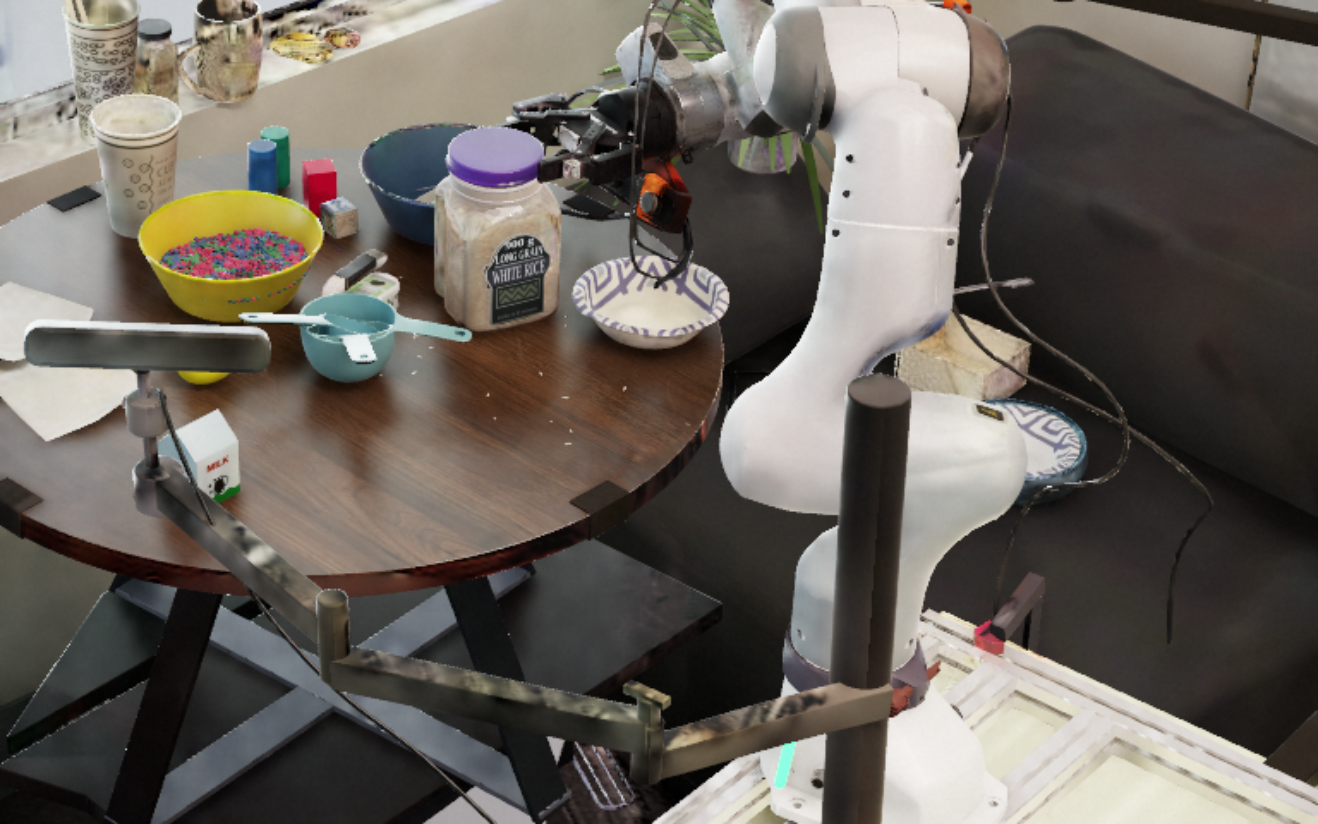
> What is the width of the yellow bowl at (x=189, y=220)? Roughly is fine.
17 cm
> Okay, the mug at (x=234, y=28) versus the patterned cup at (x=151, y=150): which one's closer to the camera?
the patterned cup
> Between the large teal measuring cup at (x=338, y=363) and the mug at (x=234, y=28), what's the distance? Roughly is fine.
97 cm
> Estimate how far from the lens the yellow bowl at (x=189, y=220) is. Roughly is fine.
322 cm
